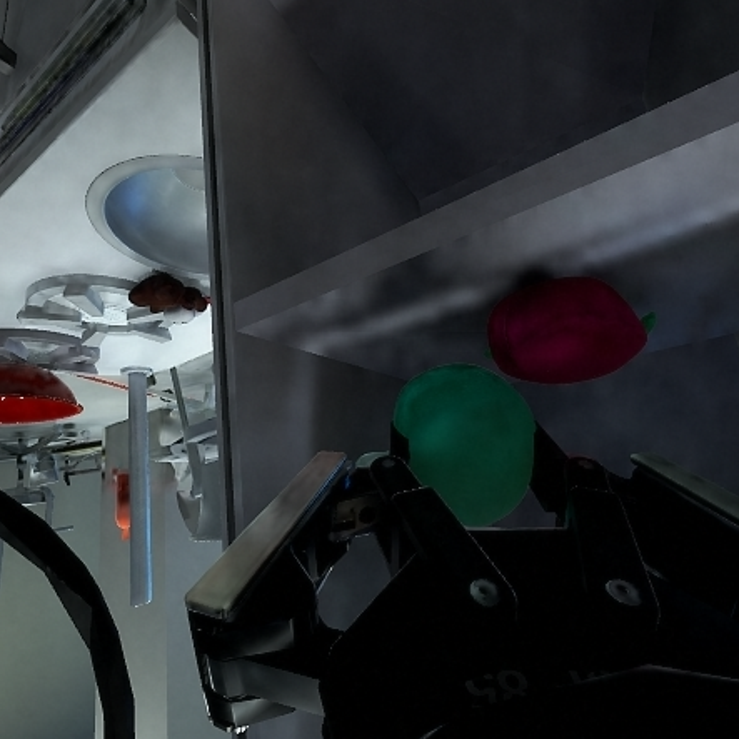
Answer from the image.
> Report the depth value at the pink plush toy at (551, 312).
Approximately 12.2cm.
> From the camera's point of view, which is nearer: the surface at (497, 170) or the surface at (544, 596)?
The surface at (544, 596).
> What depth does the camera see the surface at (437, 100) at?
Approximately 33.1cm.
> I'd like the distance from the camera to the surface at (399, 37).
Approximately 28.0cm.
